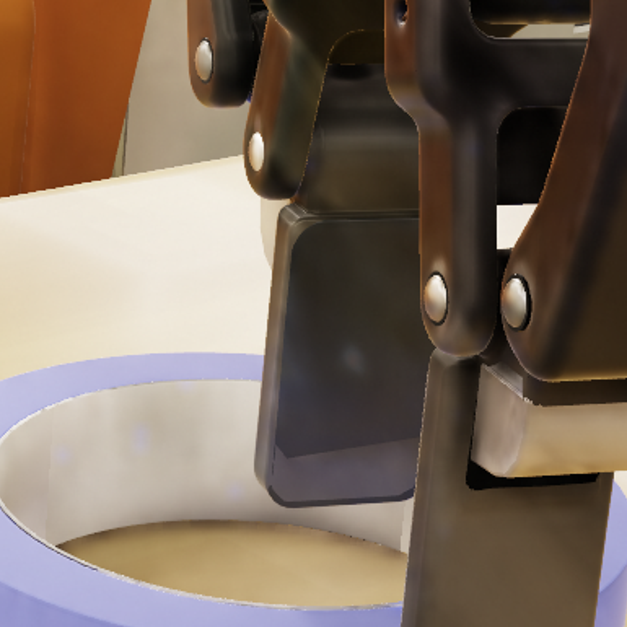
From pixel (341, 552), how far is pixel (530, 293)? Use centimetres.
15.1 cm.
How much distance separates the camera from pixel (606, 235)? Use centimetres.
28.2 cm.
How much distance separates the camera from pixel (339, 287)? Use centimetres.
36.5 cm.
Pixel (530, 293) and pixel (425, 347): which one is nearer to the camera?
Pixel (530, 293).
